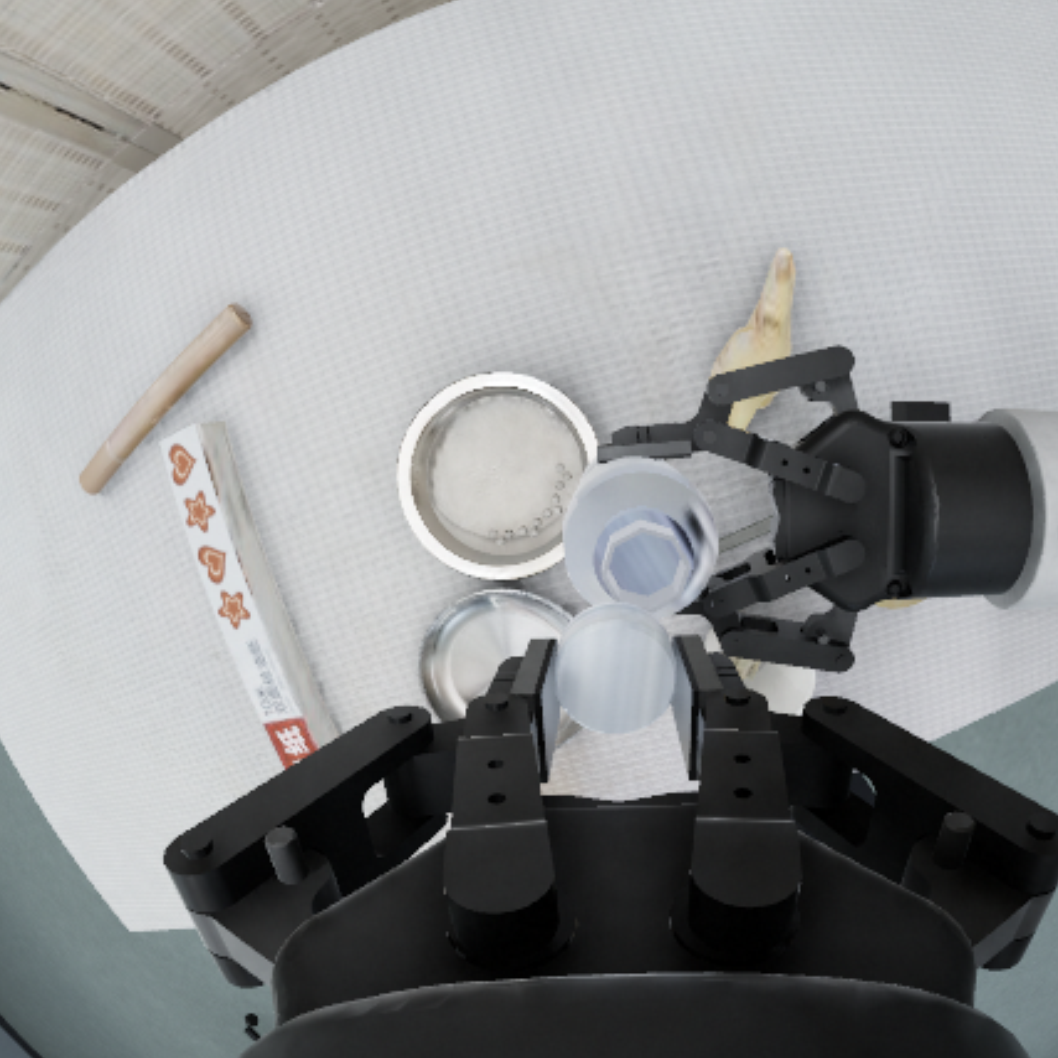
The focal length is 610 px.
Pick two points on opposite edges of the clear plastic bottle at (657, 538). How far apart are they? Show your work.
True size: about 5.3 cm
Edge pixels: (563, 520), (718, 550)
Size in pixels = sqrt((718 - 563)^2 + (550 - 520)^2) = 158 px
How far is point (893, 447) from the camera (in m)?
0.218
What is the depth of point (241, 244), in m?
0.362
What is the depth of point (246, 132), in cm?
33.1
